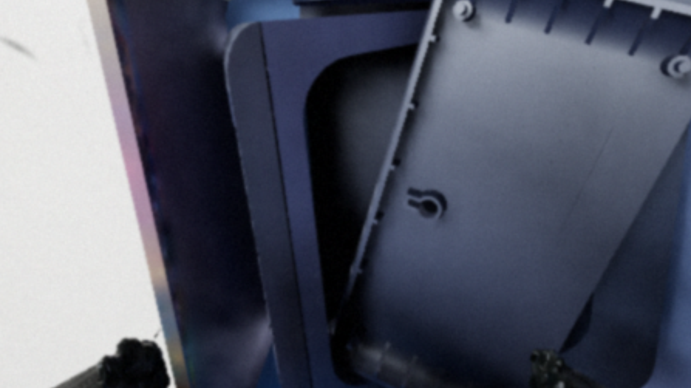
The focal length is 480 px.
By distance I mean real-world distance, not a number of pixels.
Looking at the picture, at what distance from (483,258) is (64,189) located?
0.613 ft

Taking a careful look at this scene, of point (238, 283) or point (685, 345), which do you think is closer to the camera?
point (685, 345)

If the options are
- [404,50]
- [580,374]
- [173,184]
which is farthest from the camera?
[404,50]

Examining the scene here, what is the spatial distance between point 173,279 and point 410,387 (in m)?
0.093

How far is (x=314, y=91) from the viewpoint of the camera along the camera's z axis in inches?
7.52

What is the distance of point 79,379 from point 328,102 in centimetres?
14.0

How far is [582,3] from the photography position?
0.123m

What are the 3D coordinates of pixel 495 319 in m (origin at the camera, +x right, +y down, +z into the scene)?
(0.049, 0.041, 0.157)

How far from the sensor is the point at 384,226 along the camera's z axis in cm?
16.2

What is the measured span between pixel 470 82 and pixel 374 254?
0.064 meters

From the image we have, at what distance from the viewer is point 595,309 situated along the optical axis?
0.148 metres

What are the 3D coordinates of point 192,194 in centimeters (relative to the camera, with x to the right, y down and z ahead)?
(-4.8, 0.0, 14.9)

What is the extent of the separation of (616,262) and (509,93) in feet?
0.193

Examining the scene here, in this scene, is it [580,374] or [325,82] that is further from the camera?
[325,82]

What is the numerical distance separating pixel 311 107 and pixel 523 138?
8.6cm

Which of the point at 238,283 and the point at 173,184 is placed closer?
the point at 173,184

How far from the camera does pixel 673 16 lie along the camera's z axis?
116mm

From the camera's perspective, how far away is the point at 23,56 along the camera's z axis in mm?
202

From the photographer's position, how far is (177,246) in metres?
0.136

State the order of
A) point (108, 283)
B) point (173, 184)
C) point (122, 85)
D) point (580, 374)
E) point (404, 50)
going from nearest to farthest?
point (580, 374)
point (122, 85)
point (173, 184)
point (404, 50)
point (108, 283)

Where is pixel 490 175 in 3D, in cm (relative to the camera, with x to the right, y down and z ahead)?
(4.4, -0.5, 14.5)

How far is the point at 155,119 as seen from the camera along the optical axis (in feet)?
0.422

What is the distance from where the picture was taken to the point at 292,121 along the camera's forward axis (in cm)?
13.1
